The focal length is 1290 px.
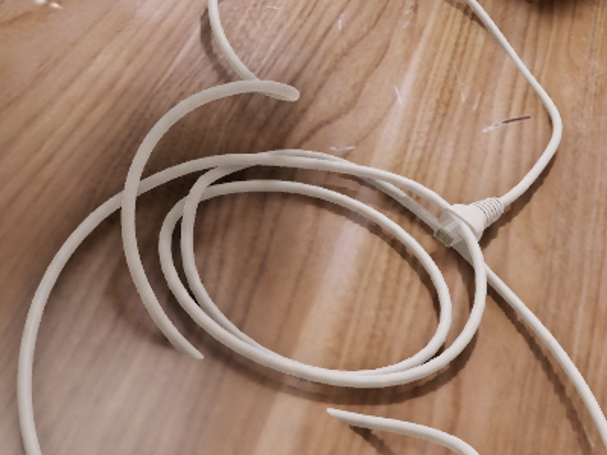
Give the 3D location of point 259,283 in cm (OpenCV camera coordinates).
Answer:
(-1.8, 2.4, 54.8)

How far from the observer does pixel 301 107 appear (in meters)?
0.645

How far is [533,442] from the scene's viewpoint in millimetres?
525

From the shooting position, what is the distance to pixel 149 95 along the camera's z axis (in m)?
0.618

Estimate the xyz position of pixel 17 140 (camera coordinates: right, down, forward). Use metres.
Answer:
(-0.120, -0.037, 0.571)

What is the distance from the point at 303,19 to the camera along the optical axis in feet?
2.302

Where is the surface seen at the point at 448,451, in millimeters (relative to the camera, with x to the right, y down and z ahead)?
(57, 89, 509)

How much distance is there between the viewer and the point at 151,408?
486 millimetres

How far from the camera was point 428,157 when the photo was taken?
2.116 feet

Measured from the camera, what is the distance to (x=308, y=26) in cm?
69.8

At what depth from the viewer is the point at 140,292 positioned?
1.659 feet

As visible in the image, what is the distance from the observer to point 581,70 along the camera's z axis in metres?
0.748
